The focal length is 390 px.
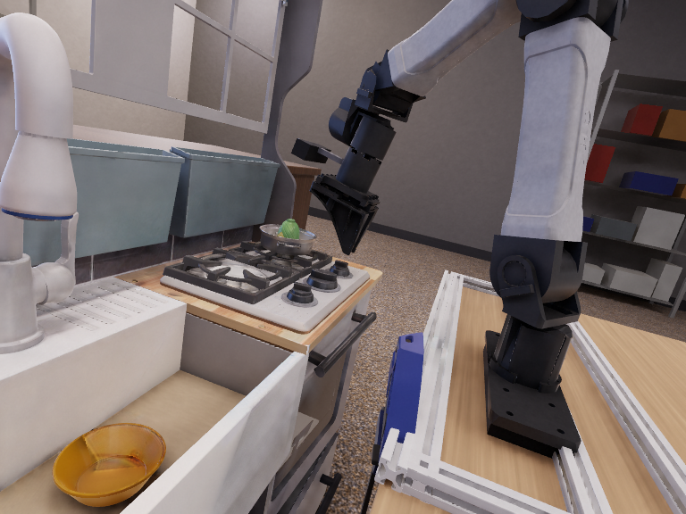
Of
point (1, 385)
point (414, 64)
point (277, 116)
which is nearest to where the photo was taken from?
point (1, 385)

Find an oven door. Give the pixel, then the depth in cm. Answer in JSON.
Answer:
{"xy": [318, 485], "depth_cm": 74.8}

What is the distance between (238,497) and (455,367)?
0.850ft

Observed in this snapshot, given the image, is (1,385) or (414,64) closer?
(1,385)

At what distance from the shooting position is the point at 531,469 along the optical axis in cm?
30.4

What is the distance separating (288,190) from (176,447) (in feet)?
1.632

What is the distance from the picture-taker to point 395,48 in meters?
0.517

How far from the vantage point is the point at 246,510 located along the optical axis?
14.90 inches

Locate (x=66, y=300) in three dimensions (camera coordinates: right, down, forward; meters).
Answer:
(-0.296, 0.046, 0.413)

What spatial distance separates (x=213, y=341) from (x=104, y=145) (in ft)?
0.831

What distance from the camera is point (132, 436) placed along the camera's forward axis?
1.159 ft

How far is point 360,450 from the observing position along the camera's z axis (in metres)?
1.030

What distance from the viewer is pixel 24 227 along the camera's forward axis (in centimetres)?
34.7

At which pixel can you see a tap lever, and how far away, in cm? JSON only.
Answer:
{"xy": [59, 277], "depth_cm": 34.3}

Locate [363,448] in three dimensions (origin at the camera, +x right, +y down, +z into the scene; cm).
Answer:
(5.6, 51.5, 103.9)

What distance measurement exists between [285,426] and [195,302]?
0.181 meters

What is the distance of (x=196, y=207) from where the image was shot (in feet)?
1.837

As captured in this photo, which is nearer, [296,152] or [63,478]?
[63,478]

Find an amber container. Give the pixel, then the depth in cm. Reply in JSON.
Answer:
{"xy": [80, 470], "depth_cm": 32.5}

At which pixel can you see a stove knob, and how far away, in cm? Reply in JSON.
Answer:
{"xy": [301, 293], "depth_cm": 49.8}

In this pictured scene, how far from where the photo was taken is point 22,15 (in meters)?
0.214
